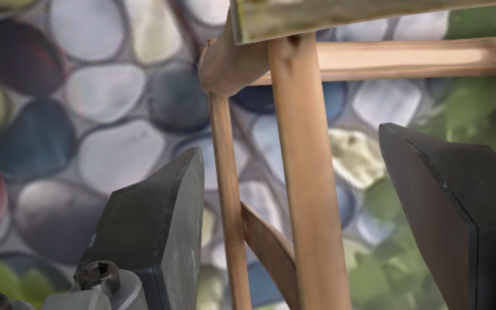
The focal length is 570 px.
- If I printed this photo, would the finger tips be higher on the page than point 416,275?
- Yes
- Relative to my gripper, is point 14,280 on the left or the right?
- Left
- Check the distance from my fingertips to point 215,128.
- 16.7 cm
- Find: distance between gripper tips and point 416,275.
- 27.8 cm
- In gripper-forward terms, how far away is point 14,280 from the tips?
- 14.5 cm
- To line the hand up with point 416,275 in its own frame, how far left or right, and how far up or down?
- 10.3 cm to the right / 17.4 cm down
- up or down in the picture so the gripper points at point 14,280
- Down
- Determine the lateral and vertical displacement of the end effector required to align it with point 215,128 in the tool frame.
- 2.6 cm to the left / 5.5 cm down
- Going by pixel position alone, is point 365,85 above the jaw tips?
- Yes
